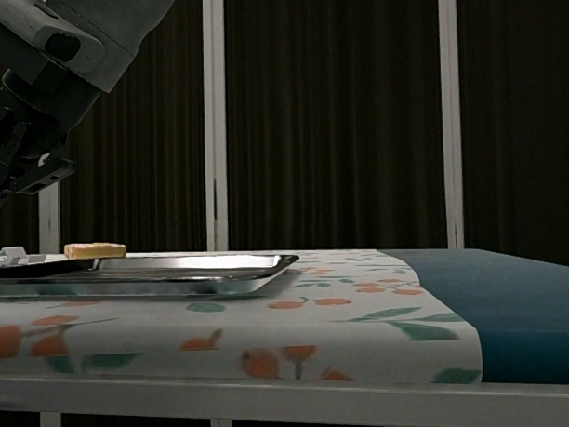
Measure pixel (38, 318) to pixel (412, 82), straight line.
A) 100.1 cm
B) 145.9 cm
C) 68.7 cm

A

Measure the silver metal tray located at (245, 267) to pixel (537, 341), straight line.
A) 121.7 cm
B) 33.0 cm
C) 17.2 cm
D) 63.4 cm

B

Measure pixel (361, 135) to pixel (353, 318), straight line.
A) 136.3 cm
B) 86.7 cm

B

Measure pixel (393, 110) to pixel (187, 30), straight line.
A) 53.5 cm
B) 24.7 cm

A

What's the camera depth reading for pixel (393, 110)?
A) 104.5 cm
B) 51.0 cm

A

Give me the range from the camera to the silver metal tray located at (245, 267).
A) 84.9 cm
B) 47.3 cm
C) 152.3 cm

B

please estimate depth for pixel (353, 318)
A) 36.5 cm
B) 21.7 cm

B

